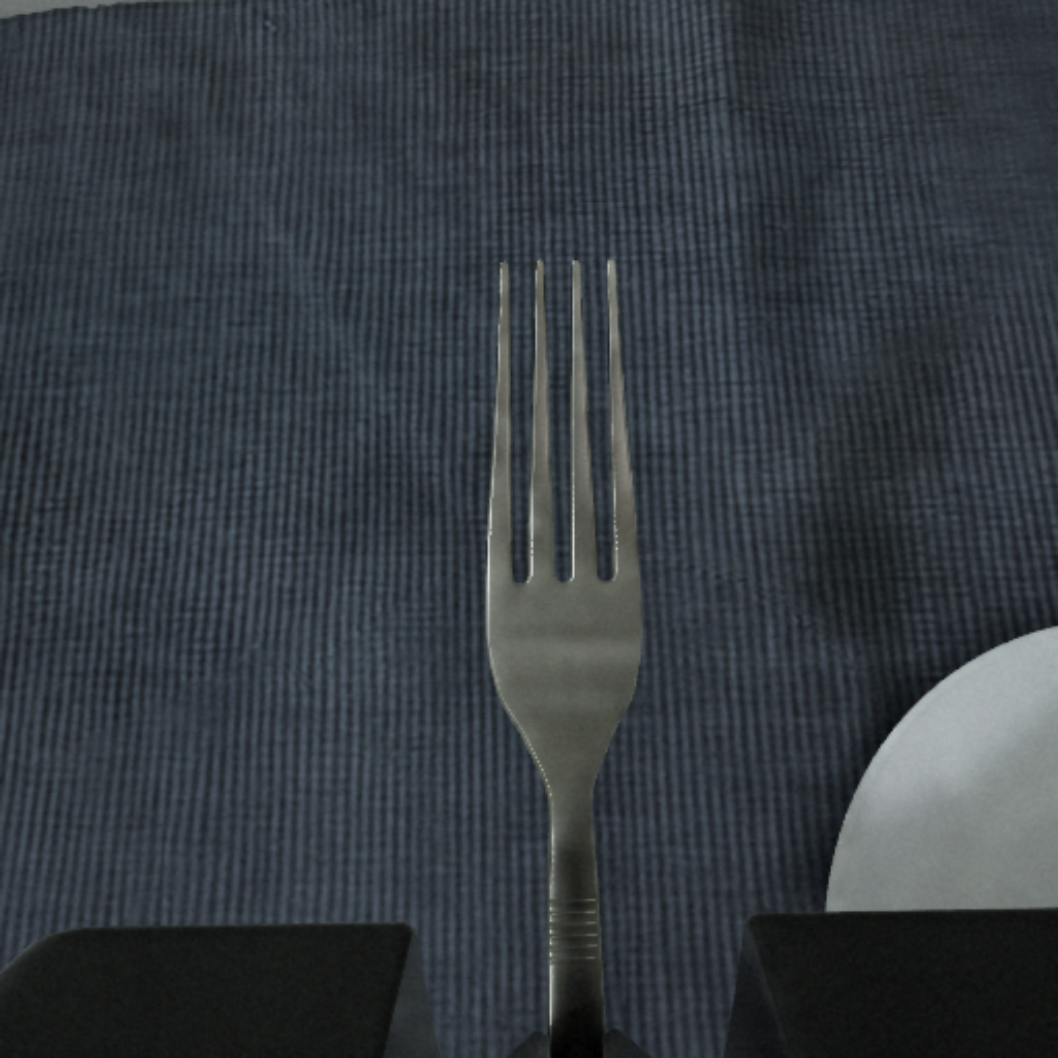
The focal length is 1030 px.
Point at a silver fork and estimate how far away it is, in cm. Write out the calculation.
Pixel: (546, 658)
Opposite edges: (490, 658), (640, 658)
Size in pixels = 640 - 490 = 150 px
Physical size ≈ 2.4 cm
Depth = focal length · physical size / size in pixels = 1030 · 2.4 / 150 = 16.5 cm
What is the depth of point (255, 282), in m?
0.26
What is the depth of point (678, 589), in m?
0.24
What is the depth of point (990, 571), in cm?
23.4
